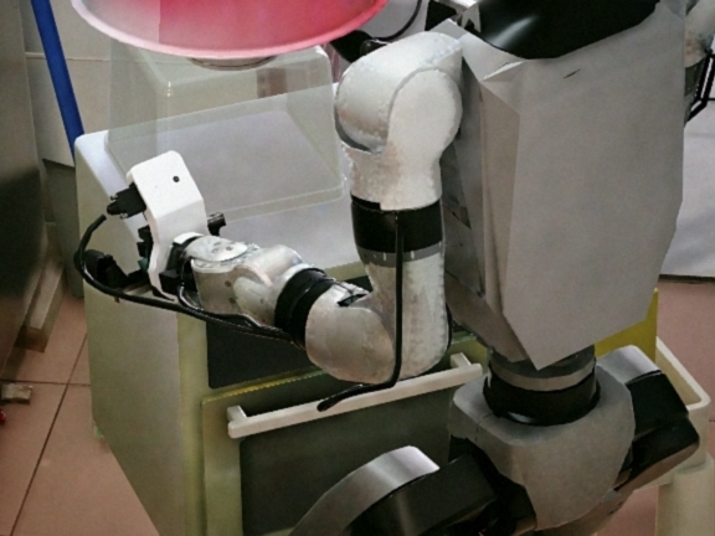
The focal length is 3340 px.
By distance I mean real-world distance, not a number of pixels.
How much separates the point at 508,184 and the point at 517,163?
0.021 metres

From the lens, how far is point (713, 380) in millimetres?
3991

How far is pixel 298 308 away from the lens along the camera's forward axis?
8.466ft

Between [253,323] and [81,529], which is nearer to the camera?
[253,323]

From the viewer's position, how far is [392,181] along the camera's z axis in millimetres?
2457

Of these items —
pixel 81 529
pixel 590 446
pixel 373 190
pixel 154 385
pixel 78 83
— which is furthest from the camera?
pixel 78 83

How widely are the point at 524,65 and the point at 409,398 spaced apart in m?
0.577

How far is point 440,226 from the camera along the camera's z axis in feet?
8.177

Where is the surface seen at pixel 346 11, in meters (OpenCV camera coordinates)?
(-0.009, -0.214, 2.788)

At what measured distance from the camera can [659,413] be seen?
2.787 metres

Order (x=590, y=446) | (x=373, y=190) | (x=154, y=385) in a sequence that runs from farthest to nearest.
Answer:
(x=154, y=385) → (x=590, y=446) → (x=373, y=190)

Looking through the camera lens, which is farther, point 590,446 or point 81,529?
point 81,529

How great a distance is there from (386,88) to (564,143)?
0.154m

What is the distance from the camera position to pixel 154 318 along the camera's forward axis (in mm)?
2913

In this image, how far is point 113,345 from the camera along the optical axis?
3.079 meters

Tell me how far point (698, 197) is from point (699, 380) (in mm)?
393

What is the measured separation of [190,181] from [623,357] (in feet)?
1.317

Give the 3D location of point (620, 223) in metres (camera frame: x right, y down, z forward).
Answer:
(0.204, -0.034, 2.592)

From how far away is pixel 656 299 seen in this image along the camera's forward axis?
3.175m

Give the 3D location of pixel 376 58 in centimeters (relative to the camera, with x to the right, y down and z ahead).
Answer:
(1.4, -15.5, 247.4)

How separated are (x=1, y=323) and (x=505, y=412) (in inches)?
53.92

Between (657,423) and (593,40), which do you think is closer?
(593,40)

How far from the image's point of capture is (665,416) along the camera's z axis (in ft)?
9.150
